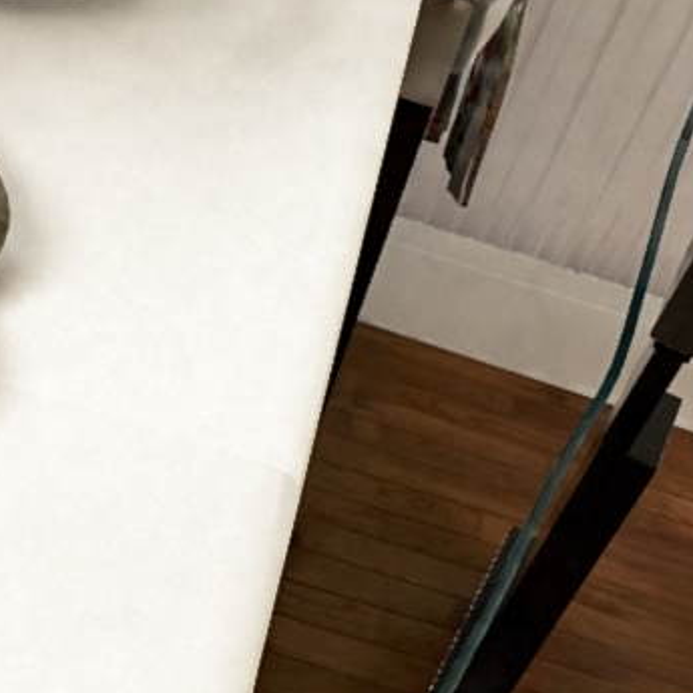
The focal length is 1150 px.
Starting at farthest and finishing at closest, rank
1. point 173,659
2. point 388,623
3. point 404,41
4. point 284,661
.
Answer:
point 388,623 > point 284,661 > point 404,41 > point 173,659

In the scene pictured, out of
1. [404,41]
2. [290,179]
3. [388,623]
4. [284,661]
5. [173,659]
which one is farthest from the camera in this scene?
[388,623]

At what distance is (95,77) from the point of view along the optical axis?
28.8cm

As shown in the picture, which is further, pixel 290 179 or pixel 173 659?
pixel 290 179

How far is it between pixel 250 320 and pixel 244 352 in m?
0.01

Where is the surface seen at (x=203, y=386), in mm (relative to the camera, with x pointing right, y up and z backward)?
(-26, -7, -209)

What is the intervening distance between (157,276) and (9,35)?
0.10 meters

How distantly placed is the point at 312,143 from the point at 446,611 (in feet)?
4.04

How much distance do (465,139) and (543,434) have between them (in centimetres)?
69.2

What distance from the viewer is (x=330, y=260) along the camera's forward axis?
0.832 feet

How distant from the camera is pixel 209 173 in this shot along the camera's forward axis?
26.7cm

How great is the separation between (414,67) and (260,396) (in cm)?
60.1

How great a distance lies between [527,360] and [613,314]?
0.16 m

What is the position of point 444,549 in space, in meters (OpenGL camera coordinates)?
(0.133, -0.274, -1.539)

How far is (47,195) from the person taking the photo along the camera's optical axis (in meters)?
0.24

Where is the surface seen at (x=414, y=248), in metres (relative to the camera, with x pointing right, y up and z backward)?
(0.104, 0.150, -1.798)

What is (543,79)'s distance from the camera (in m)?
1.64

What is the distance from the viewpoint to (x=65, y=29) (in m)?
0.30

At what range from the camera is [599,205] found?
1734mm

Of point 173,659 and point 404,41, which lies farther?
point 404,41

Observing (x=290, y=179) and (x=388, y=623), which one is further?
(x=388, y=623)

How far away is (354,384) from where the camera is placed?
5.779ft

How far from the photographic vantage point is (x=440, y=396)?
1799 millimetres
